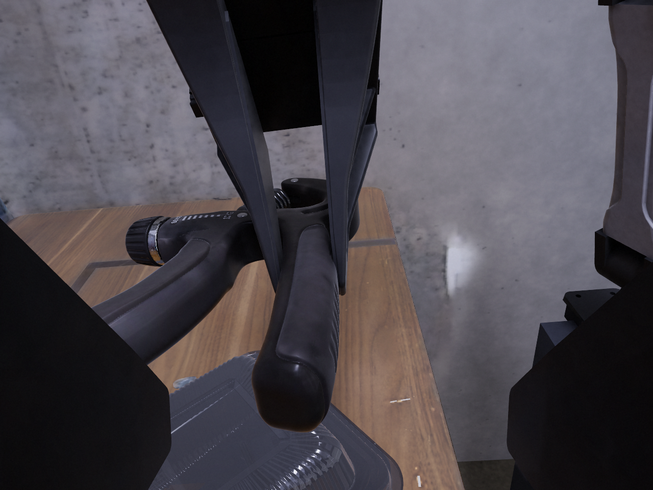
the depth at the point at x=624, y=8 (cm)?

31.2 centimetres

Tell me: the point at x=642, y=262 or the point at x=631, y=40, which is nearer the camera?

The point at x=631, y=40

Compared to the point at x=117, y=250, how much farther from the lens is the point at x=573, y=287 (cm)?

26.8 centimetres

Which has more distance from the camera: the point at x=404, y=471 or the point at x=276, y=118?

The point at x=404, y=471

